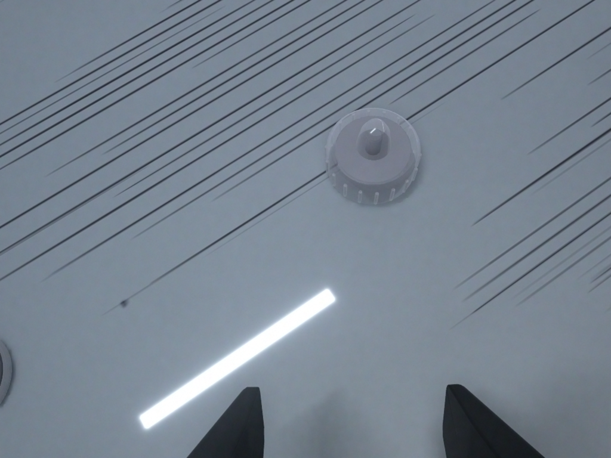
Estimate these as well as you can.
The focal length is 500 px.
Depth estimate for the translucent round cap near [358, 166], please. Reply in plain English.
Looks like 154 mm.
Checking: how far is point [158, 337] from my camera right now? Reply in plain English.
About 154 mm from the camera.
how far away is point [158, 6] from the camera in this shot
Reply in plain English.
That's 198 mm.
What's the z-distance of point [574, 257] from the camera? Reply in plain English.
I'd estimate 154 mm.
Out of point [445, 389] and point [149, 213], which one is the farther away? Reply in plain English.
I'd go with point [149, 213].
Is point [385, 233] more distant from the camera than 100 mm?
Yes.
